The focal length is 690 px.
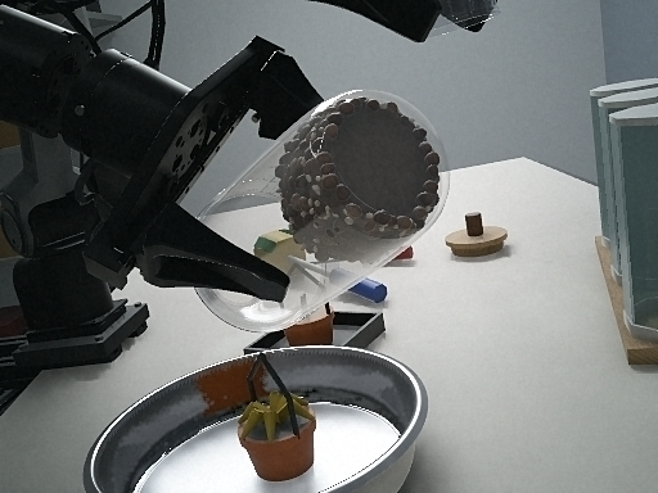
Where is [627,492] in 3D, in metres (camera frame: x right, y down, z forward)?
(0.176, 0.145, 0.406)

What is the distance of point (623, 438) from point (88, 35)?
0.420 metres

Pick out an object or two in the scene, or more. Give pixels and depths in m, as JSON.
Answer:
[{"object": "yellow plant", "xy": [274, 430], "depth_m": 0.466}, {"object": "wooden lid", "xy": [489, 240], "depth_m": 0.885}]

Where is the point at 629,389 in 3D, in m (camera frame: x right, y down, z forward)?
(0.225, 0.107, 0.516)

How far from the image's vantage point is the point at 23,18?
345 mm

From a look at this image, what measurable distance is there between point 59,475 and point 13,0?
0.367 metres

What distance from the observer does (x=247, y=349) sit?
67.8cm

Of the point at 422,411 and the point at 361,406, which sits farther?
the point at 361,406

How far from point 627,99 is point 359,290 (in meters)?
0.352

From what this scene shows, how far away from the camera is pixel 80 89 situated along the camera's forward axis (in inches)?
13.20

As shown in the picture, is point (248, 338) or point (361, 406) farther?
point (248, 338)

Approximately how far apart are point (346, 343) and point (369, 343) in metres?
0.044

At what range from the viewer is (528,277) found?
0.788 meters

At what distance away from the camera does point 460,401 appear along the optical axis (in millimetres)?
545

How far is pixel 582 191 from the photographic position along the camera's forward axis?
3.725ft

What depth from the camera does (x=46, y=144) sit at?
71.7 centimetres

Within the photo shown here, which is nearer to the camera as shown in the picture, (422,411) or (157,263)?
(157,263)

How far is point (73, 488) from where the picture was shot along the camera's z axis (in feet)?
1.719
